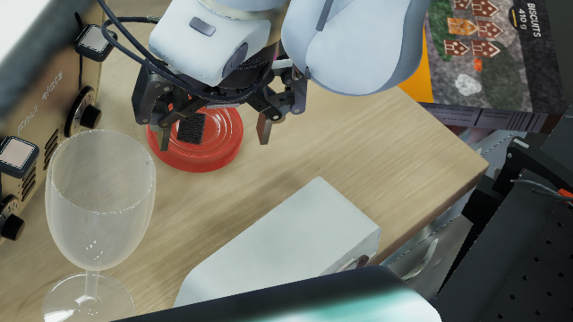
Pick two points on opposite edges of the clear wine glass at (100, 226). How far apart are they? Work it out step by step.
Physical span: about 7.4 cm
Edges: (48, 224), (147, 228)
Span in the image = sqrt((147 - 48)^2 + (228 - 224)^2) = 99 px
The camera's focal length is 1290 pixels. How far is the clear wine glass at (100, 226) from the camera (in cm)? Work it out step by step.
Depth = focal length * physical span / span in the image = 1290 * 7.4 / 99 = 96.4 cm
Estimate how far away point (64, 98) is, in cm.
111.7
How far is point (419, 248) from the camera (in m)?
1.77
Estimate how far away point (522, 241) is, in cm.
119.9
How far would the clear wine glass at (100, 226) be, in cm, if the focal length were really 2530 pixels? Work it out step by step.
Depth = focal length * physical span / span in the image = 2530 * 7.4 / 99 = 189.1 cm
